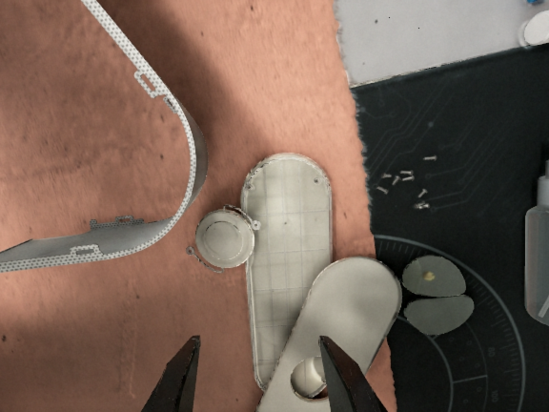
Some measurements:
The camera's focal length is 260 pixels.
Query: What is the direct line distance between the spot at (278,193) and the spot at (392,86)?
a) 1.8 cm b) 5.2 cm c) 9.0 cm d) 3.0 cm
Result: c
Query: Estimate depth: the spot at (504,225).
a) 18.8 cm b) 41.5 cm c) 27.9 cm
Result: a
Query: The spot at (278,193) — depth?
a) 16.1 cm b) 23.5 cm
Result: a
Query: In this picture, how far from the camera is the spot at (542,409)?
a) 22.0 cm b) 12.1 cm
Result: a
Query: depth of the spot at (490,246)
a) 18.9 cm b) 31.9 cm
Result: a
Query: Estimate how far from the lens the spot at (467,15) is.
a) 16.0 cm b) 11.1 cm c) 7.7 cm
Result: a
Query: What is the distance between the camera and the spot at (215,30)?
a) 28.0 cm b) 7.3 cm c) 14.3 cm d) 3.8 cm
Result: c
